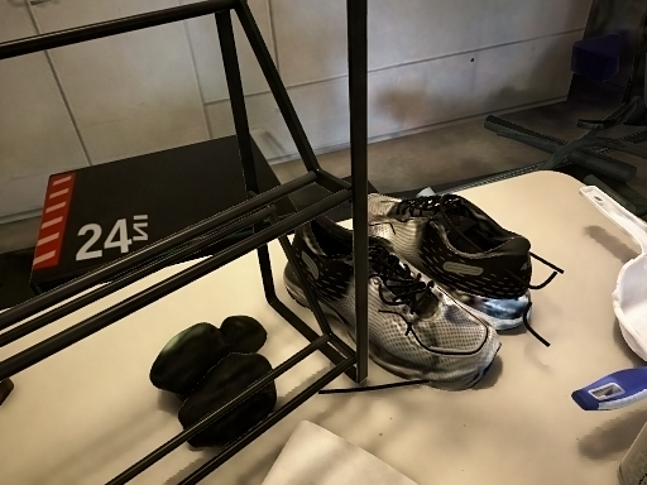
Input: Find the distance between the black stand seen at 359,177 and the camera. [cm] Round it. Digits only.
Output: 35
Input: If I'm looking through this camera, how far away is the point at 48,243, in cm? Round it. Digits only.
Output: 138
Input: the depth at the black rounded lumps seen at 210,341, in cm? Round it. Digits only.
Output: 51
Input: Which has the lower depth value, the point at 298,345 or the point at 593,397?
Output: point at 593,397
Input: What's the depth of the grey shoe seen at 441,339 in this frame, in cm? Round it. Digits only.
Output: 49
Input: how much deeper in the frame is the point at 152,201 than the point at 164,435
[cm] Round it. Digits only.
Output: 104
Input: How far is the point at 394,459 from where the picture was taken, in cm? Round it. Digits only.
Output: 44
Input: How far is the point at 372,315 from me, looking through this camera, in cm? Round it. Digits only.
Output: 51
